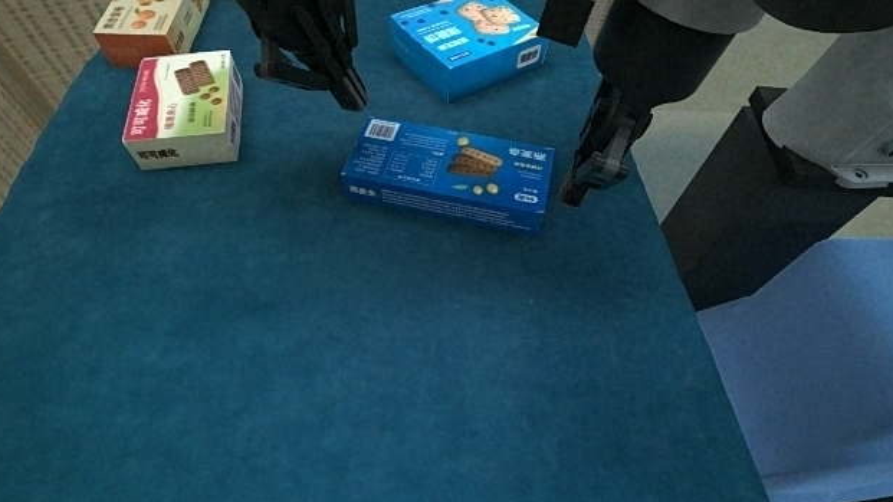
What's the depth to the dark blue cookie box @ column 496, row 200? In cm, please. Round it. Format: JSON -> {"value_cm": 44}
